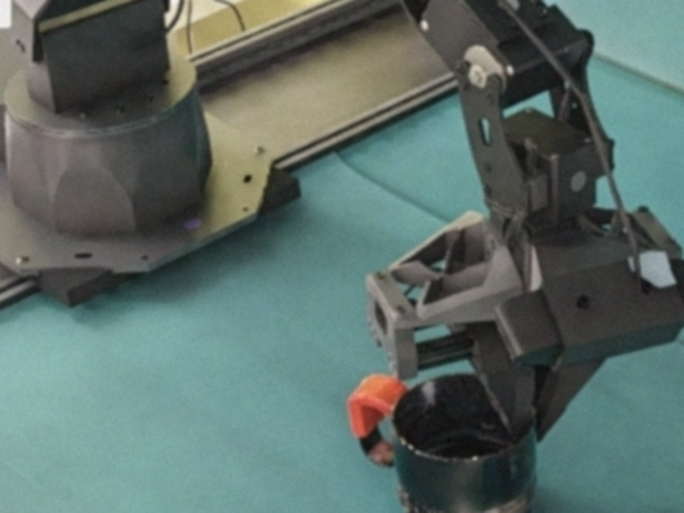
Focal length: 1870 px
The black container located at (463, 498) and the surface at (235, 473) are 155 millimetres apart.
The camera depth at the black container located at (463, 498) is 926 millimetres.
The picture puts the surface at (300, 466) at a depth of 1026 millimetres.
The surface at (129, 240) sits 1190 millimetres from the camera.
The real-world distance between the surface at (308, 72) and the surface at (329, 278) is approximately 307 millimetres.
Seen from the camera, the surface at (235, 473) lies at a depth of 1025 millimetres.
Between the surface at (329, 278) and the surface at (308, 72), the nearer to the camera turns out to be the surface at (329, 278).
